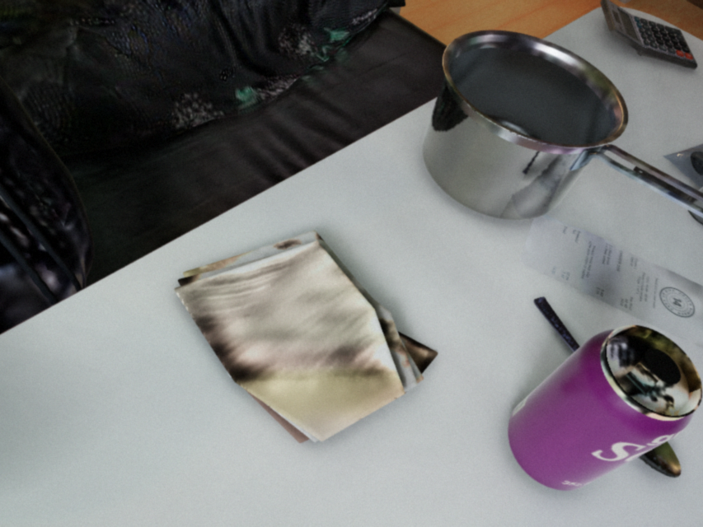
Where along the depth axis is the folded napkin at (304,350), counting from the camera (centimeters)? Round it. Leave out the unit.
38
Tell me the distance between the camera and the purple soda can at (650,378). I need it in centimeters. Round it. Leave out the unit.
29
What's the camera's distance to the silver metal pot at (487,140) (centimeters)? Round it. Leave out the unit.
45
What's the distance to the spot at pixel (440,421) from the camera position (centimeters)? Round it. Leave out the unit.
38
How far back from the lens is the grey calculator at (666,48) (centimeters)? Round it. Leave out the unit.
79
